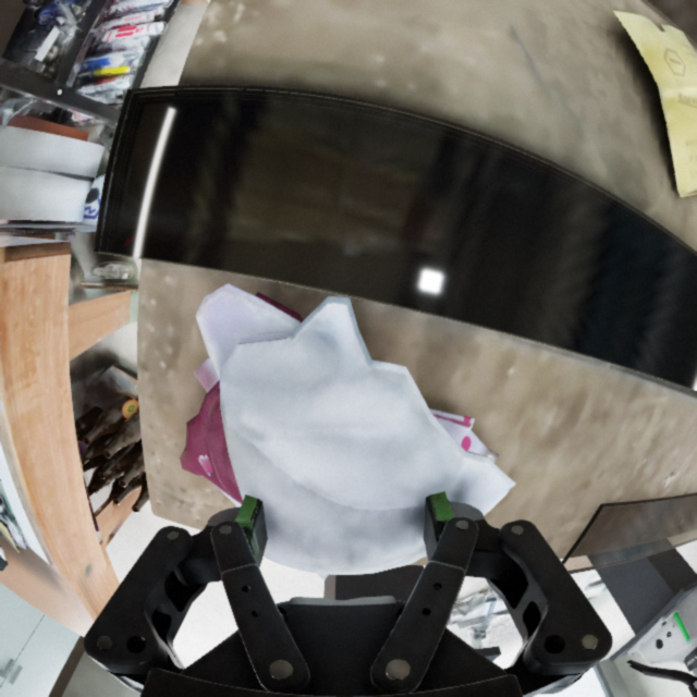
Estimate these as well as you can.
Which one is less deep in the scene, the black strip at pixel (181, 198) or the long brown strip at pixel (648, 518)? black strip
Tell me the distance from the viewpoint to the spot at (120, 58). Report lengths in mm. Just the number. 598
Depth to the spot at (410, 318), please. Report lengths in mm. Just the number. 169
